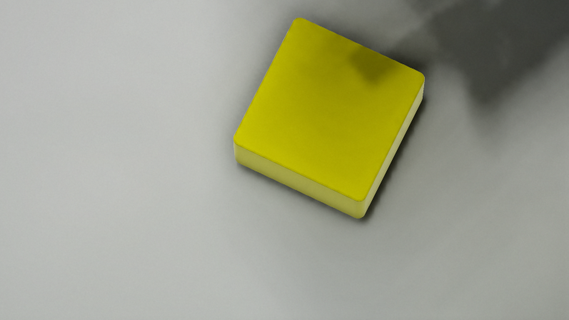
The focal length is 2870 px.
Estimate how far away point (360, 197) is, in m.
0.581
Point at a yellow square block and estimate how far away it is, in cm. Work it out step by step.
Location: (349, 124)
Endpoints: (292, 188), (363, 46)
Span in the image = sqrt((363 - 292)^2 + (188 - 46)^2) = 159 px
Actual span ≈ 3.3 cm
Distance = focal length * actual span / span in the image = 2870 * 3.3 / 159 = 59.6 cm
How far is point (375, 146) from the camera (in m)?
0.585
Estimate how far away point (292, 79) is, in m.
0.589
